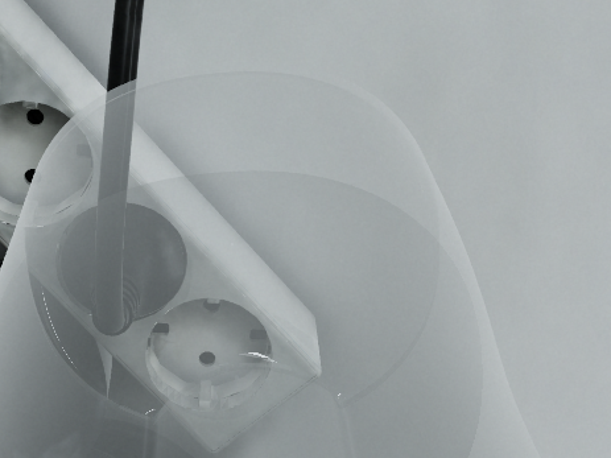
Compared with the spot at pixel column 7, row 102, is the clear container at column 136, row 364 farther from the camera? no
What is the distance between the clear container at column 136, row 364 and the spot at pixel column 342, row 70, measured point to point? The 3D distance between the clear container at column 136, row 364 and the spot at pixel column 342, row 70 comes to 11.5 inches.
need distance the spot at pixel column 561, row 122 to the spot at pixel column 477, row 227 A straight line from the spot at pixel column 561, row 122 to the spot at pixel column 477, row 227 would be 1.7 inches long.
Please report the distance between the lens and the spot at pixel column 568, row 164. Seen from the camera, the spot at pixel column 568, row 164 lies at a depth of 19.0 inches.
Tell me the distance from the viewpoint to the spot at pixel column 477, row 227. Along the camera's viewing axis, the spot at pixel column 477, row 227 is 19.3 inches out.
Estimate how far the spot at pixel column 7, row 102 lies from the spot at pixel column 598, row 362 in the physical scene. A straight line from the spot at pixel column 598, row 362 to the spot at pixel column 7, row 102 would be 8.7 inches long.
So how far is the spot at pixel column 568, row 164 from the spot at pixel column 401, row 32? The segment joining the spot at pixel column 568, row 164 and the spot at pixel column 401, row 32 has a length of 2.8 inches.
